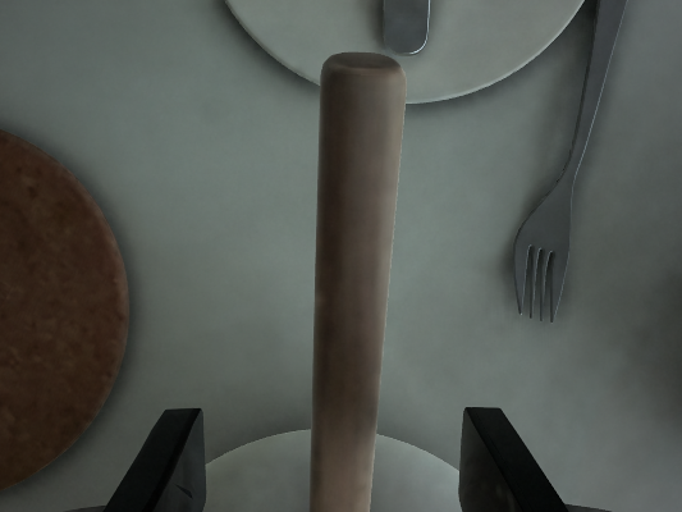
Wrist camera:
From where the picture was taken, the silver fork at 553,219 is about 10.7 in away.
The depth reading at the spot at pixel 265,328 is 10.6 in.
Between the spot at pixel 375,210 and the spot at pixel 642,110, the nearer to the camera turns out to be the spot at pixel 375,210.
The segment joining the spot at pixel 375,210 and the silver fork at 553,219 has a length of 8.4 in.
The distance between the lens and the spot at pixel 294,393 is 10.6 in.
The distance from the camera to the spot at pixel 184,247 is 10.6 in.
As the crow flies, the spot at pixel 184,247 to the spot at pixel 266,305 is 1.9 in.
